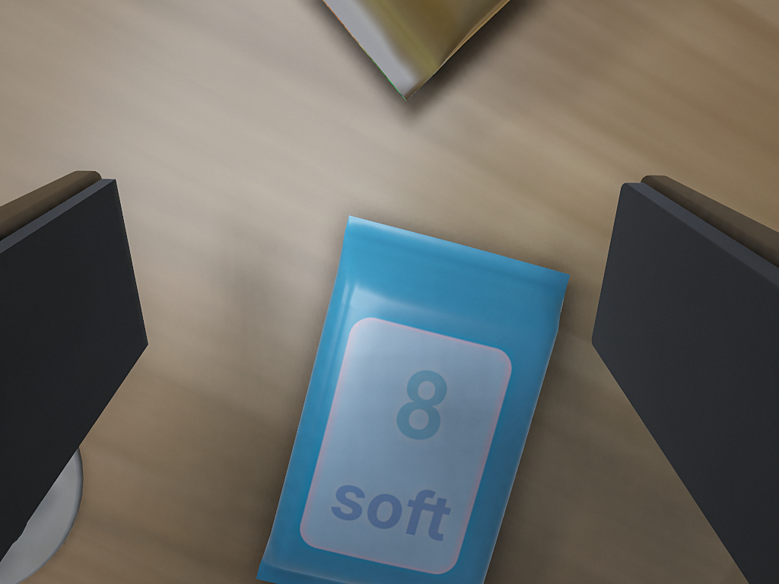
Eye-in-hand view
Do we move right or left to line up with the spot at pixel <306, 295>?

left

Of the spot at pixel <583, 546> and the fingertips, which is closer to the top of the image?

the fingertips

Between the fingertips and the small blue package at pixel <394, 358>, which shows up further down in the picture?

the small blue package at pixel <394, 358>

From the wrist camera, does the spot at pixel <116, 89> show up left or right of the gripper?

left

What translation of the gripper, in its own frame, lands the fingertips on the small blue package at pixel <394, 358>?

right 0.2 inches, then down 1.4 inches, then forward 1.0 inches

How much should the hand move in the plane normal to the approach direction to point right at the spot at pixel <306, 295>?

left 0.7 inches, then down 1.1 inches

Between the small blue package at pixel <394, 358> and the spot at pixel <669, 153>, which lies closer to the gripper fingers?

the small blue package

